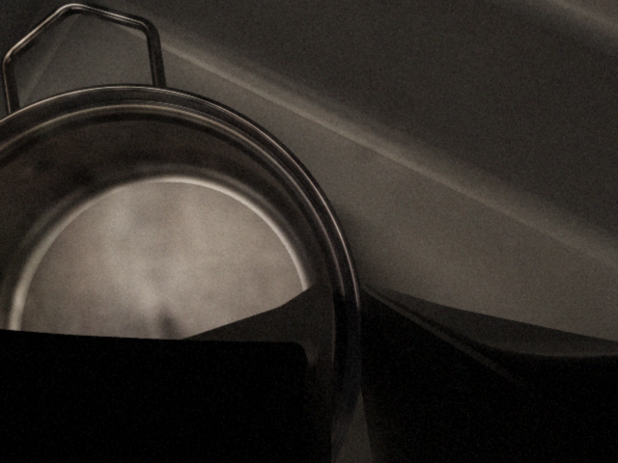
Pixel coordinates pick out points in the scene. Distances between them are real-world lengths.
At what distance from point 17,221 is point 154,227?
0.109 ft

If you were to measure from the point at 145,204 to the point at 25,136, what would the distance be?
0.032m

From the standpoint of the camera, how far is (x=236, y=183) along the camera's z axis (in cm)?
13.1

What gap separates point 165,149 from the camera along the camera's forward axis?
0.424 ft

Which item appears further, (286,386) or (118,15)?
(118,15)

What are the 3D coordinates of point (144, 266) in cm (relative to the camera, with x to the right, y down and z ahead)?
(-4.1, 0.9, 13.0)

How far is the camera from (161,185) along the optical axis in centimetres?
13.3

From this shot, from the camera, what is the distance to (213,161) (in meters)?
0.130

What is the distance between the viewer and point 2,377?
2.6 centimetres

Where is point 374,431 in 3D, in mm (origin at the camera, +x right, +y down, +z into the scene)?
(10, 32, 82)

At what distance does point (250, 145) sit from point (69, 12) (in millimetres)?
53

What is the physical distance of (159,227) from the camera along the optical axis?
0.431 ft

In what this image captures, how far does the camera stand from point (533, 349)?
0.034m

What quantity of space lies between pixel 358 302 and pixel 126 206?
70 mm

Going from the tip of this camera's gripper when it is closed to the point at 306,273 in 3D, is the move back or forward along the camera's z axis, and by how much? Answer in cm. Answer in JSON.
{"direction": "forward", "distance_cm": 2.4}

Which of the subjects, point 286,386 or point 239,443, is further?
point 286,386

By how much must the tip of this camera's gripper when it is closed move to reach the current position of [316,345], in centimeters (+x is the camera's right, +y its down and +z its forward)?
(-0.6, -0.6, -6.5)

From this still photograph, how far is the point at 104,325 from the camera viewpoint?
12.9 cm

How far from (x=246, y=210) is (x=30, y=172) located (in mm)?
50

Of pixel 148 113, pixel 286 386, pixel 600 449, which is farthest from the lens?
pixel 148 113

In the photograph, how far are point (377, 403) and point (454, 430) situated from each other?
0.038m

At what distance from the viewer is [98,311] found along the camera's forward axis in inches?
5.10

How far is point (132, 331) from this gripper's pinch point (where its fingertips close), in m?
0.057

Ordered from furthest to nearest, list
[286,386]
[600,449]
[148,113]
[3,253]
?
[3,253]
[148,113]
[286,386]
[600,449]

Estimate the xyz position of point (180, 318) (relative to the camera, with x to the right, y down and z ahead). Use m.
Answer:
(-0.032, 0.021, 0.127)
